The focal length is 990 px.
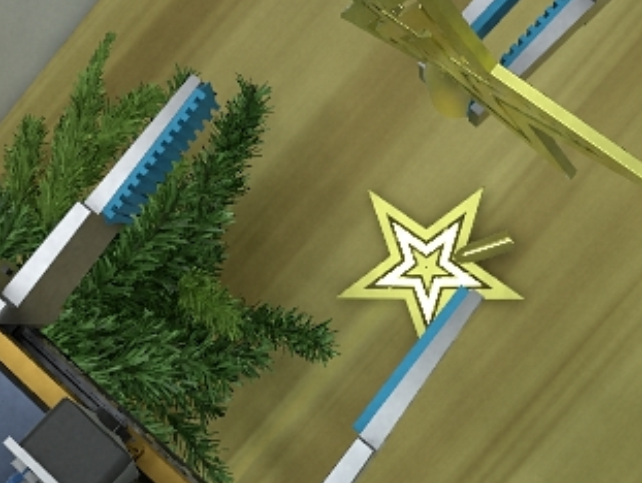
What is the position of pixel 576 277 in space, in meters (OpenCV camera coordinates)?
(0.194, 0.027, 0.765)

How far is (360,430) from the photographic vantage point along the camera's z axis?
0.892 feet

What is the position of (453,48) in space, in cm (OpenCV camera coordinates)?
(3.1, -4.5, 23.1)

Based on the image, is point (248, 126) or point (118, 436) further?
point (248, 126)

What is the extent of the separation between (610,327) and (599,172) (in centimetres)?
11.7

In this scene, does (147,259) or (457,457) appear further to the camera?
(457,457)

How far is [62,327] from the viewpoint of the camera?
0.526 meters

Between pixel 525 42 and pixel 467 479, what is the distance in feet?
1.741

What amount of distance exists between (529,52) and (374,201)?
1.597 feet

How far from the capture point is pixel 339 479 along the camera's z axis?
26.6cm

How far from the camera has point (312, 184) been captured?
808 millimetres

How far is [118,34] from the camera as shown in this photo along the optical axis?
847 millimetres

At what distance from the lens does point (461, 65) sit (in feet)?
0.802

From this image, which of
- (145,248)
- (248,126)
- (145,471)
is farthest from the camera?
(248,126)

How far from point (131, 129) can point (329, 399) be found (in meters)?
0.317

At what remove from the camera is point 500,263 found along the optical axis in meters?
0.777

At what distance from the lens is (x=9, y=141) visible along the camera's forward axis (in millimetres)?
862

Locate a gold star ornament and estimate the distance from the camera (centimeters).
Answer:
(409,27), 24.5 centimeters
